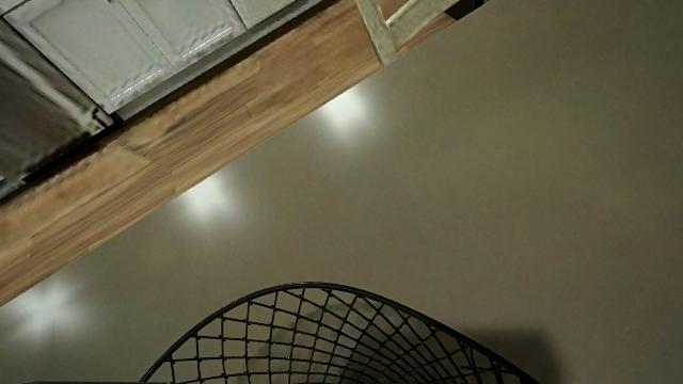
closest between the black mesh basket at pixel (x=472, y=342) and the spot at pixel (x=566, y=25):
black mesh basket at pixel (x=472, y=342)
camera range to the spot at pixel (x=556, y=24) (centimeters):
35.7
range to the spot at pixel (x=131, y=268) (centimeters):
36.4
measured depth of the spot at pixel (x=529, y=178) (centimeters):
28.3
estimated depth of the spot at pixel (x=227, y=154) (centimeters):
187.6
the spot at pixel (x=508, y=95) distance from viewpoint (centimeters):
33.1
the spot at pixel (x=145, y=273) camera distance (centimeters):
35.5
